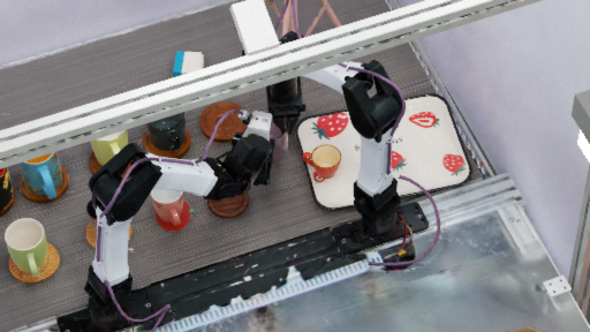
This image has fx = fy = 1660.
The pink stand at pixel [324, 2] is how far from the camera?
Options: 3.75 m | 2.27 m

3.75 m

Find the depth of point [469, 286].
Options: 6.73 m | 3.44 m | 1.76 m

3.44 m

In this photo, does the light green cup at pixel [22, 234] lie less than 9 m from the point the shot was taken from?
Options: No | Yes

Yes

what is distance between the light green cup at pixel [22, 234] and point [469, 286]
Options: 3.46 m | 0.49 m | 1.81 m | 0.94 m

0.94 m

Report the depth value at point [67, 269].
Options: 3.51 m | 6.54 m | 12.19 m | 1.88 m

3.51 m

